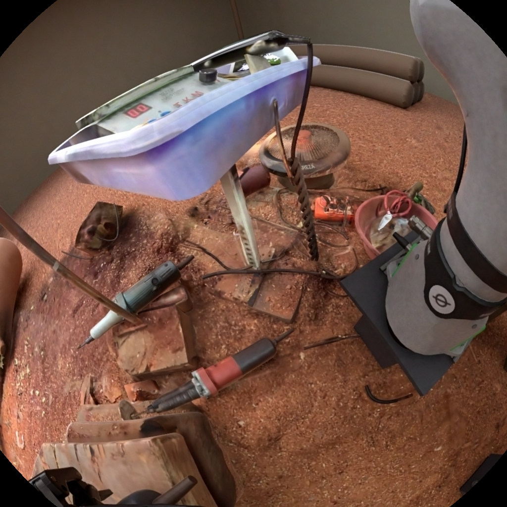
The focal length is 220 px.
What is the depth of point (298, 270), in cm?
55.3
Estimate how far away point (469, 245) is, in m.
0.116
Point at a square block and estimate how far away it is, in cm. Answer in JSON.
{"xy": [167, 339], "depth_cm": 45.0}
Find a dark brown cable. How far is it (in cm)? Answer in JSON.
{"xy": [292, 153], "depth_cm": 30.5}
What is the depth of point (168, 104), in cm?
17.5
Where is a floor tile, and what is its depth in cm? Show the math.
Pixel: (282, 306)
Opposite edges: (260, 286), (300, 300)
Apparent size = √((300 - 260)² + (300 - 286)²) = 42 px
Real size ≈ 11.1 cm
Distance = focal length · real size / apparent size = 220 · 11.1 / 42 = 58.1 cm
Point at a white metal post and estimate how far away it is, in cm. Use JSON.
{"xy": [239, 215], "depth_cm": 43.9}
